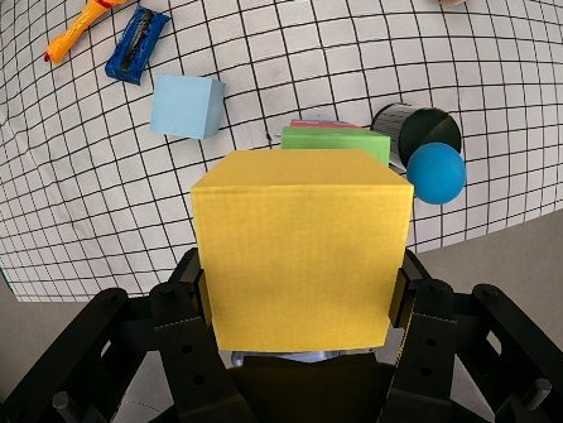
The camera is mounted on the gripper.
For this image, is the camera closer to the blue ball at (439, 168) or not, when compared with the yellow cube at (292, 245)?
no

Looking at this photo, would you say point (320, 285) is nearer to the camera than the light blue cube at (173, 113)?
yes

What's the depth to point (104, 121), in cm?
Maybe 37.6cm.

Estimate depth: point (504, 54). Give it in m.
Its depth is about 0.318m.

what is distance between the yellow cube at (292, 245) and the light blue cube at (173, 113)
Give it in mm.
That's roughly 277mm.

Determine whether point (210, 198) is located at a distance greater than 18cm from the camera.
no

